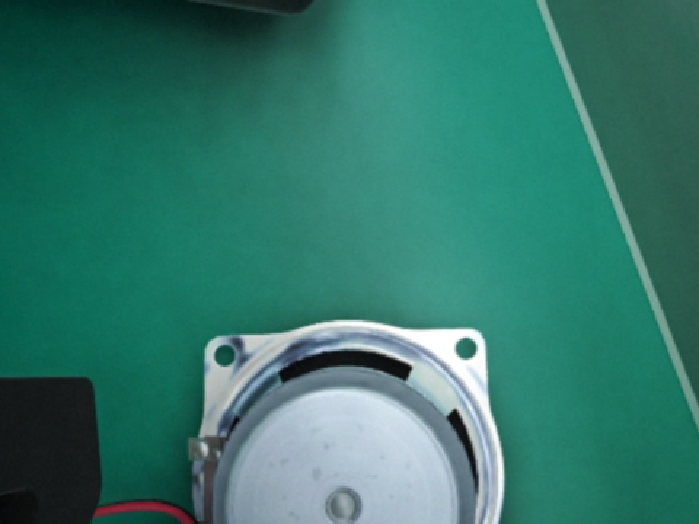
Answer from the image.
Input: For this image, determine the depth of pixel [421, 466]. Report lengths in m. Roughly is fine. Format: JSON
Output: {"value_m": 0.12}
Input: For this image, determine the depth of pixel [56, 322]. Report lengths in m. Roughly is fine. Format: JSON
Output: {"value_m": 0.16}
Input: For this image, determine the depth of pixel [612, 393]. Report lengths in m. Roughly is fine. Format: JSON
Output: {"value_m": 0.16}
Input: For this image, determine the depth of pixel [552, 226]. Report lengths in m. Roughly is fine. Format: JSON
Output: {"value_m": 0.16}
